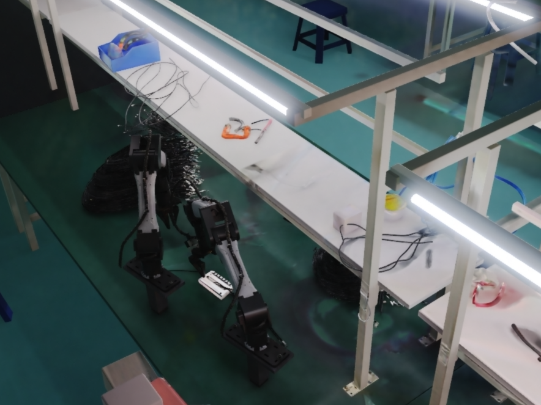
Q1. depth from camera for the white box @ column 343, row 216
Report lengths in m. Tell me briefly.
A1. 1.93 meters, roughly.

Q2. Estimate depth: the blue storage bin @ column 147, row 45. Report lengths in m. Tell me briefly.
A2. It's roughly 2.83 meters from the lens.

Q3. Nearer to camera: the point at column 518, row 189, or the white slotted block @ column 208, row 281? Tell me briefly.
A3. The point at column 518, row 189 is nearer the lens.

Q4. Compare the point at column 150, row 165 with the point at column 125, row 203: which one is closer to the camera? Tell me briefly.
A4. Going with the point at column 150, row 165.

